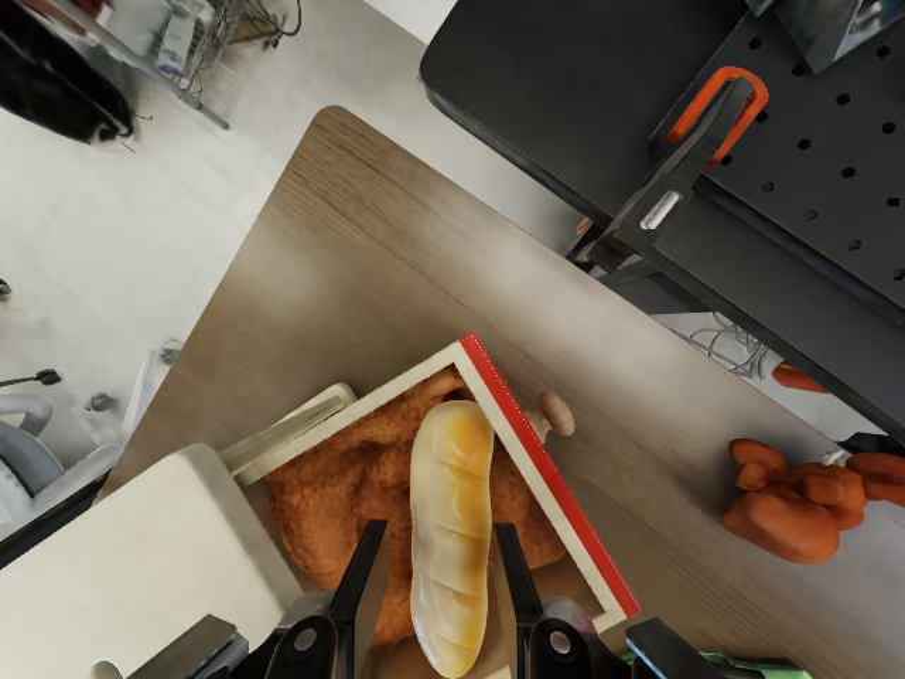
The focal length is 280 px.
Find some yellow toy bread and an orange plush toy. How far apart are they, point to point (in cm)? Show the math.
Yellow toy bread: at (448, 604), depth ≈ 9.6 cm
Orange plush toy: at (791, 502), depth ≈ 13.7 cm
Difference across the image ≈ 17.0 cm
Depth difference = 13.7 - 9.6 = 4.1 cm
Distance = √(difference across the image² + depth difference²) = √(17.0² + 4.1²) = 17.5 cm
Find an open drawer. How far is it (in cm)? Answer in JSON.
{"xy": [610, 590], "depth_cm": 9.6}
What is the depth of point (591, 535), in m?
0.10
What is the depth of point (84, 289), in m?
1.05
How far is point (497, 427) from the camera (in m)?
0.10
